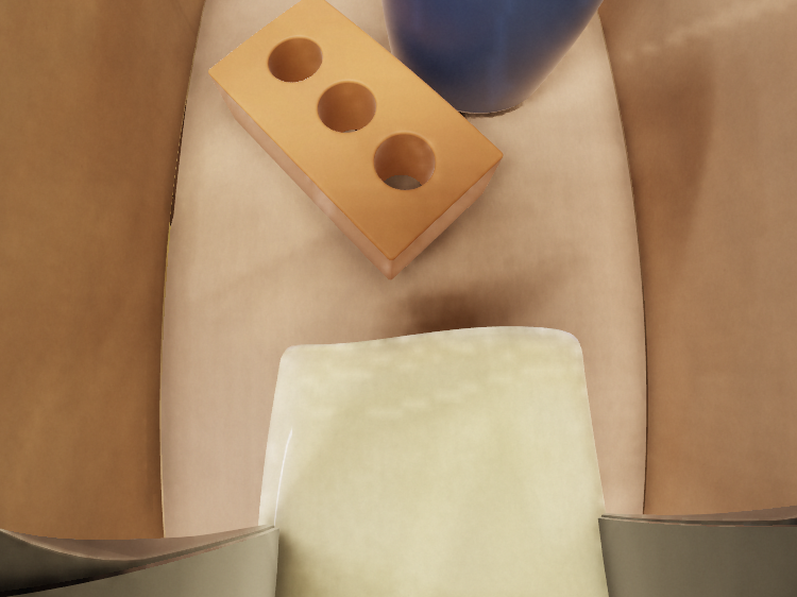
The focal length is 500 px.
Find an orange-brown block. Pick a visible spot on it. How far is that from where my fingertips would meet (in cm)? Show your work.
Where the fingertips would meet: pixel (431, 542), depth ≈ 9.4 cm
Orange-brown block: pixel (401, 133), depth ≈ 16.5 cm
Ahead = object depth - fingertip depth = 16.5 - 9.4 = 7.1 cm
Right of the fingertips ≈ -0.5 cm
Down from the fingertips ≈ -10.1 cm
Straight-line distance = √(ahead² + right² + down²) = √(7.1² + (-0.5)² + (-10.1)²) = 12.4 cm
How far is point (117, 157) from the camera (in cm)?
15.4
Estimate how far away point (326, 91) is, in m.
0.17
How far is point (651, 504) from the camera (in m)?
0.17
